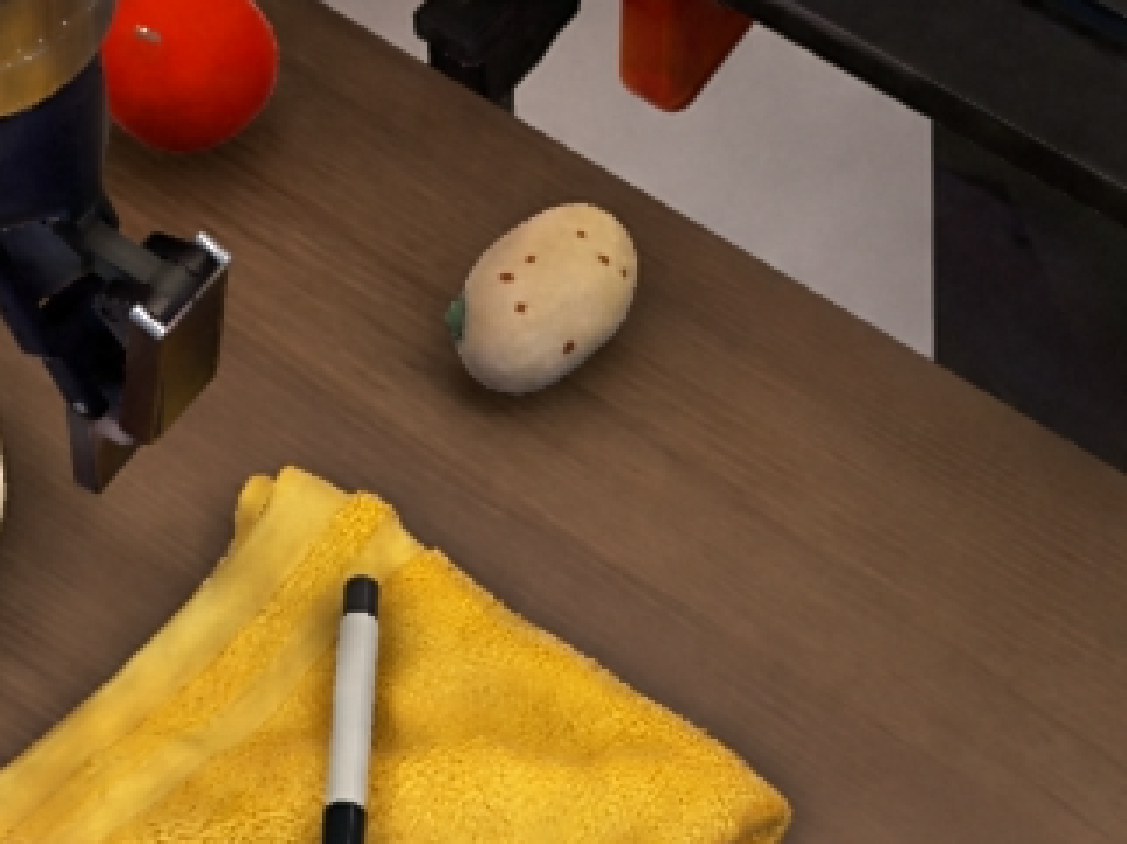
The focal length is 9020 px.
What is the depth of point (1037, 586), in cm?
246.6
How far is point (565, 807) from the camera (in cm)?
241.0
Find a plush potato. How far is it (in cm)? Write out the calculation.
Pixel: (575, 299)
Endpoints: (464, 364), (625, 229)
Size in the image = √((625 − 464)² + (364 − 229)²) = 210 px
True size ≈ 6.0 cm
Depth = focal length × true size / size in the image = 9020 × 6.0 / 210 = 257.7 cm
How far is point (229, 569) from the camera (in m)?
2.47
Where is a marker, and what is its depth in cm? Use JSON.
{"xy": [358, 590], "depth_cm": 245.1}
